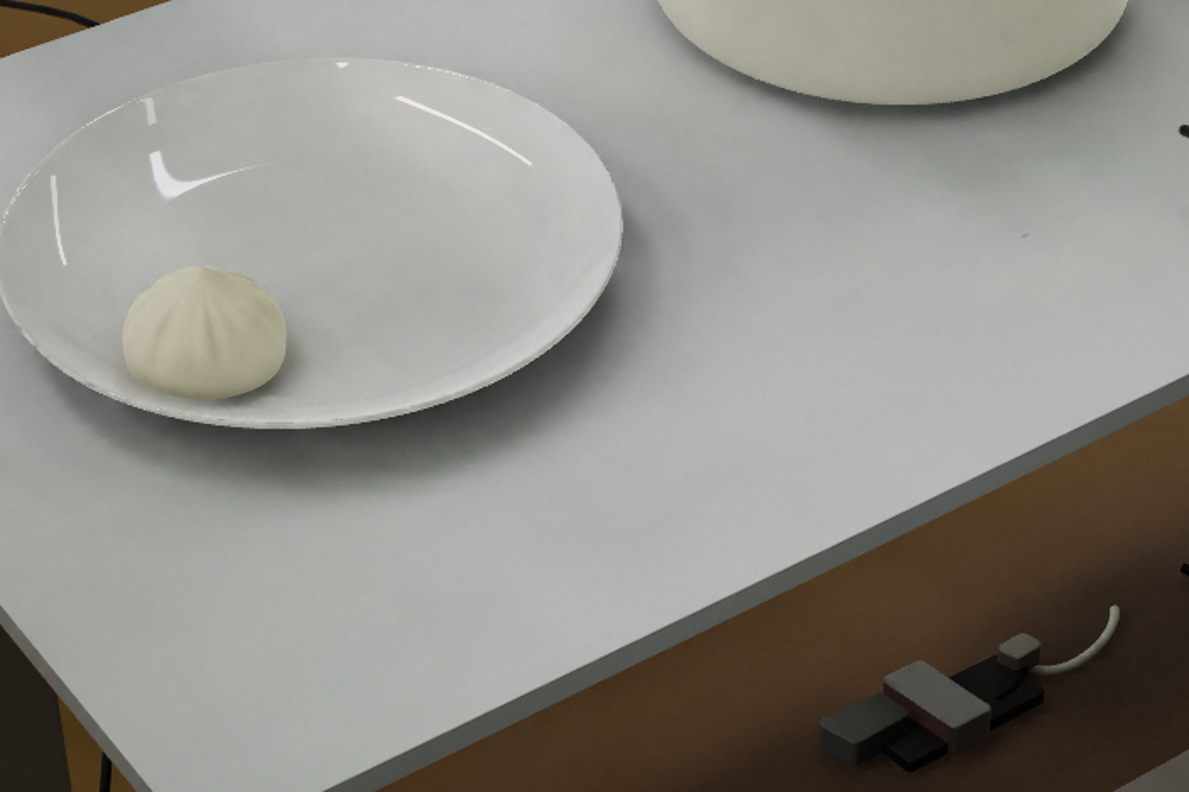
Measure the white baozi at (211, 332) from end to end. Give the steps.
True size ~ 7.8 cm
Opposite edges: (122, 332), (285, 332)
Size in the image = 285 - 122 = 163 px
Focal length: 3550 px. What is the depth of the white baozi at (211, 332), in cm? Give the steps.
Distance from the camera = focal length * true size / size in the image = 3550 * 7.8 / 163 = 169.9 cm
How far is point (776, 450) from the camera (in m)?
1.736
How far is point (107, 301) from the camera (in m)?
1.785
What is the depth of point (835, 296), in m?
1.837
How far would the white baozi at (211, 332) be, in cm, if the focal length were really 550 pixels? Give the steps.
Distance from the camera = focal length * true size / size in the image = 550 * 7.8 / 163 = 26.3 cm
